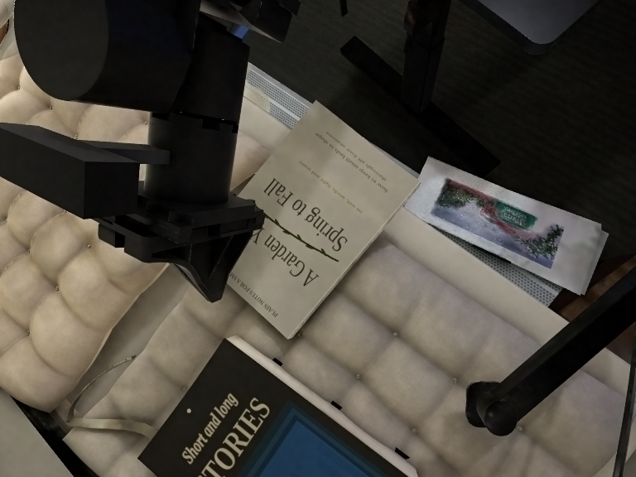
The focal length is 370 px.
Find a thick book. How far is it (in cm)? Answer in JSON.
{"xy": [322, 191], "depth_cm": 37.6}
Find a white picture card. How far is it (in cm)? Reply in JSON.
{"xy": [440, 201], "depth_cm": 62.8}
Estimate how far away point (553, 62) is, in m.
1.187
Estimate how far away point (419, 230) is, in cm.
43.9
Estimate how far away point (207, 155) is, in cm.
23.1
